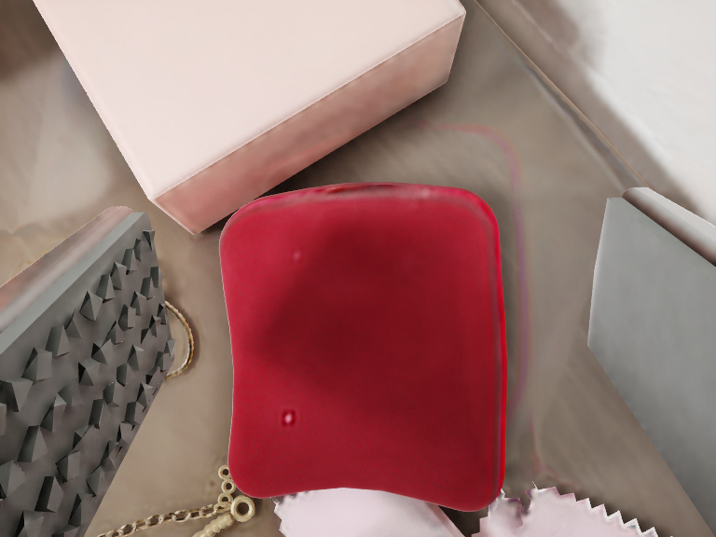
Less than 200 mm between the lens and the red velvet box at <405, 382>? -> Yes
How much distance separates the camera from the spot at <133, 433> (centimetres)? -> Around 7.8 cm
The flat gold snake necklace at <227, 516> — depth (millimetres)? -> Around 131 mm
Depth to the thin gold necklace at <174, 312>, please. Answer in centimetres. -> Around 14.0 cm
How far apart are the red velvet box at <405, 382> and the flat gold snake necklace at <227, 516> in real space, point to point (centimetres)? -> Around 5.6 cm
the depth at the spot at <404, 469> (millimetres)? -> Around 105 mm
